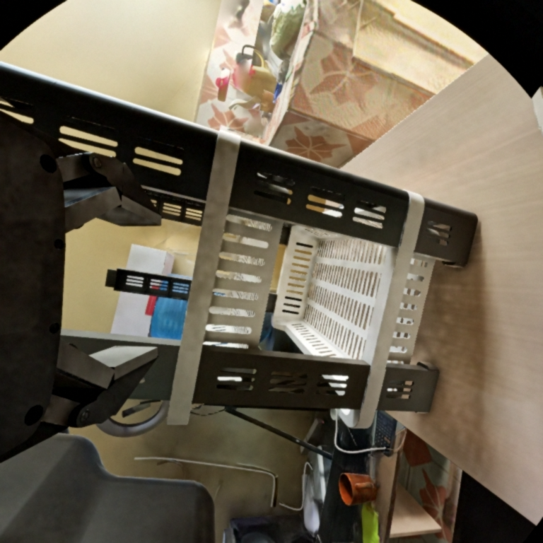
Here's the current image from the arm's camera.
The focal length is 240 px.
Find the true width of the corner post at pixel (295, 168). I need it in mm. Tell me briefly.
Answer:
Looks like 64 millimeters.
